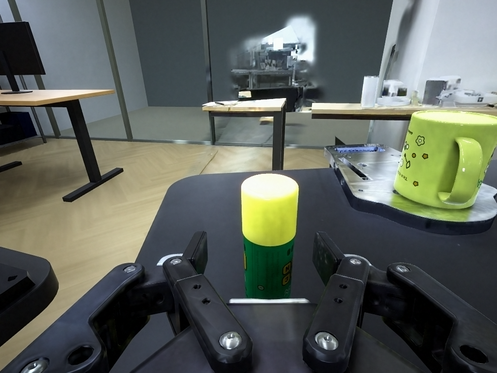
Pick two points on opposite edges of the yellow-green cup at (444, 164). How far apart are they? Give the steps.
True span ~ 12.1 cm
Endpoints: (434, 206), (459, 111)
Span in pixels = sqrt((459 - 434)**2 + (206 - 111)**2) = 98 px
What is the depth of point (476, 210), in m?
0.288
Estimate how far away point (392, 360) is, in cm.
6.9
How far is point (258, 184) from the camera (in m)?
0.136
